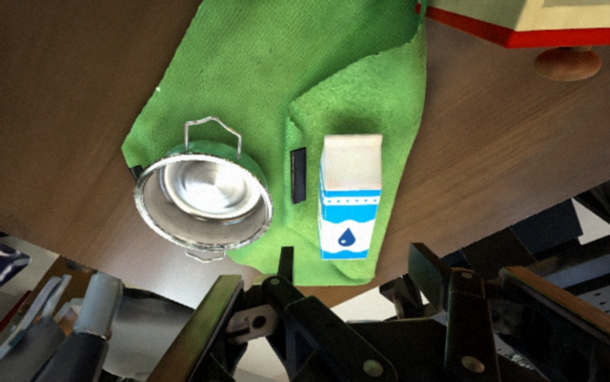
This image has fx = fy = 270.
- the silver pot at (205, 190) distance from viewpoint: 9 inches
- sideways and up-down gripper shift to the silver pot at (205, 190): left: 4 inches; up: 1 inch
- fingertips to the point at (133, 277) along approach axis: 6 inches
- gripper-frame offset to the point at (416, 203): right: 3 inches; up: 0 inches; forward: 3 inches
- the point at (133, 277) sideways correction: left: 9 inches
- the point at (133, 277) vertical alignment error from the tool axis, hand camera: down: 4 inches
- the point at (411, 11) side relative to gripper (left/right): right
